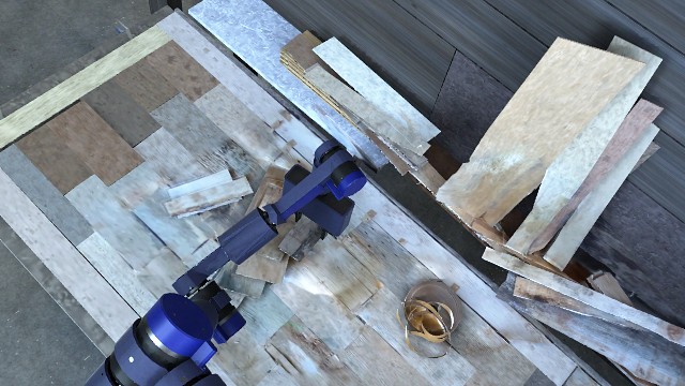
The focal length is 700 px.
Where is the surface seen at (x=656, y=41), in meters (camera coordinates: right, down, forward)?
(0.494, -0.238, 1.096)

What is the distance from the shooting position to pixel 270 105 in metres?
1.738

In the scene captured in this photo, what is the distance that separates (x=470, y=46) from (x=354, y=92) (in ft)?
0.988

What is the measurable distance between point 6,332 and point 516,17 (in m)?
1.740

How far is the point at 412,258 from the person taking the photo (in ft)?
5.174

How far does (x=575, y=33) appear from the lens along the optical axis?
1.198 meters

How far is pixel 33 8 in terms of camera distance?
2.731 m

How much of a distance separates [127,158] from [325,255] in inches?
20.08

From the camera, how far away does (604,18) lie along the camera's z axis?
1.139 metres

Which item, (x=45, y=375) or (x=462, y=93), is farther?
(x=45, y=375)

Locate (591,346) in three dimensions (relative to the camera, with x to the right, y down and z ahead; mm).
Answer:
(519, 320, 1454)

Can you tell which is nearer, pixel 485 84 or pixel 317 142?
pixel 485 84

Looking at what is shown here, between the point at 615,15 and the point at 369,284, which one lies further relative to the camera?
the point at 369,284

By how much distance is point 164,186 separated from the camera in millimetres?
1588

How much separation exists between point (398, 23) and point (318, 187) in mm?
467

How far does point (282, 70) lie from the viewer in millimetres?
1742

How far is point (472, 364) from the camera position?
147.0 cm
